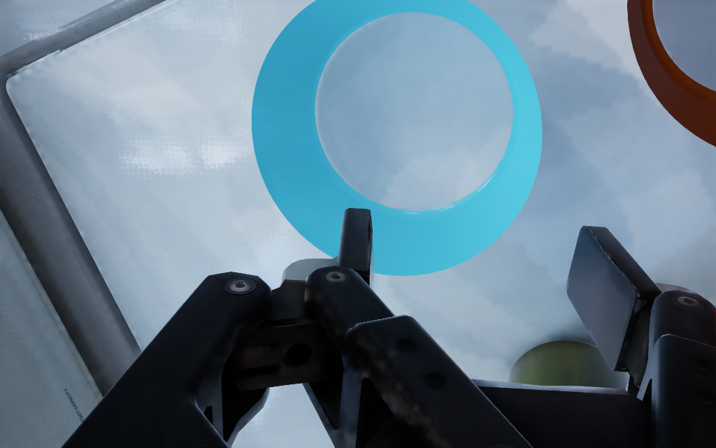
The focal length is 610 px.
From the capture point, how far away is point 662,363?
3.92 inches

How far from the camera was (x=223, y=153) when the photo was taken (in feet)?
1.050

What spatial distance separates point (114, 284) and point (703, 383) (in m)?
0.356

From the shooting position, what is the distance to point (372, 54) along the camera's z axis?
0.279 metres

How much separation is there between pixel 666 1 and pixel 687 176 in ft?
0.237

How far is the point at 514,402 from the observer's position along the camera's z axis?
0.098m

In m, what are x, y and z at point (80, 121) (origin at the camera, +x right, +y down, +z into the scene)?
(-0.155, -0.057, 0.343)

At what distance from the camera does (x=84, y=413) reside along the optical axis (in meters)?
0.402

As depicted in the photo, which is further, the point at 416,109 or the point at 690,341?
the point at 416,109

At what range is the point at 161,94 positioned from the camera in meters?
0.320

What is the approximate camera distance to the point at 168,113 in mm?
322

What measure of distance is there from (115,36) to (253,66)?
80mm

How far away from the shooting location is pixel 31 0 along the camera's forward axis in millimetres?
329

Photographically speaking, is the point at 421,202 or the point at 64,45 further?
the point at 64,45

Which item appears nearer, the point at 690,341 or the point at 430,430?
the point at 430,430

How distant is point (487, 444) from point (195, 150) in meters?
0.275

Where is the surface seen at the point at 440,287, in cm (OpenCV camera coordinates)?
(4.2, 3.2, 31.1)
